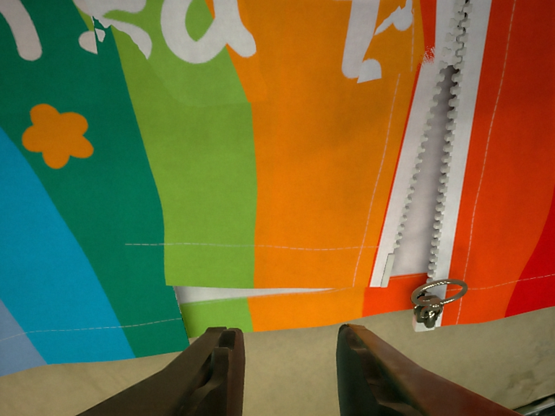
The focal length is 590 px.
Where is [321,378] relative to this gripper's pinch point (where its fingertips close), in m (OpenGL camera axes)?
(0.018, -0.058, -0.152)

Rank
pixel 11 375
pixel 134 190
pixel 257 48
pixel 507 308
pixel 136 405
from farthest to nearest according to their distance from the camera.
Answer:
pixel 11 375, pixel 507 308, pixel 134 190, pixel 257 48, pixel 136 405

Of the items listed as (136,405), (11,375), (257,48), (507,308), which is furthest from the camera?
(11,375)

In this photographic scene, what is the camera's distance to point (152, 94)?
0.523 ft

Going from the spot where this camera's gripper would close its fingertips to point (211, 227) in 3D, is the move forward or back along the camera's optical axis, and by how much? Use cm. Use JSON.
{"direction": "forward", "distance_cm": 6.5}

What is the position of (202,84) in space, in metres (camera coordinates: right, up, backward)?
(-0.020, 0.033, -0.158)

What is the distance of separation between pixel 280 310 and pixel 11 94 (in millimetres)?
124

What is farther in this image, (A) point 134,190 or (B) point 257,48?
(A) point 134,190

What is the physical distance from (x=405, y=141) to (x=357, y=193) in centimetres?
2.2

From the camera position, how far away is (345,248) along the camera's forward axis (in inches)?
7.96

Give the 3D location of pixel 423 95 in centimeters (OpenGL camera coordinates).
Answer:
(4.1, 3.2, -16.7)

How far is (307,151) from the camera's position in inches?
6.80

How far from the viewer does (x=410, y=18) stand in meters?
0.152

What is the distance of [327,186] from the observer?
0.182 meters

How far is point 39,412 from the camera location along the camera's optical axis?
0.276 metres

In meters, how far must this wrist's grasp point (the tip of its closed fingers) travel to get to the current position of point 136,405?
0.058

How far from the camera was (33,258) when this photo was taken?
0.194 meters

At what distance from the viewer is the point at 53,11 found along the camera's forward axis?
14.3 centimetres

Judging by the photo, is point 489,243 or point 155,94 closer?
point 155,94

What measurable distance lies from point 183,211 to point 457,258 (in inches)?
3.85

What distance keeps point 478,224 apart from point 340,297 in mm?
59

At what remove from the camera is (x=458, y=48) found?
15.9cm

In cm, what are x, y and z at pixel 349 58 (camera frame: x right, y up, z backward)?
(1.9, 3.9, -15.6)

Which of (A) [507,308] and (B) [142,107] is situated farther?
(A) [507,308]

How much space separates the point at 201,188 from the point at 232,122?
0.026 m

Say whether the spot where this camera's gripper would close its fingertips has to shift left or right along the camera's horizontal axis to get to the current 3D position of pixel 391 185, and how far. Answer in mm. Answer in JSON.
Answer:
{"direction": "right", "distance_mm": 34}

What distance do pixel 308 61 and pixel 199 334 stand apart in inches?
4.93
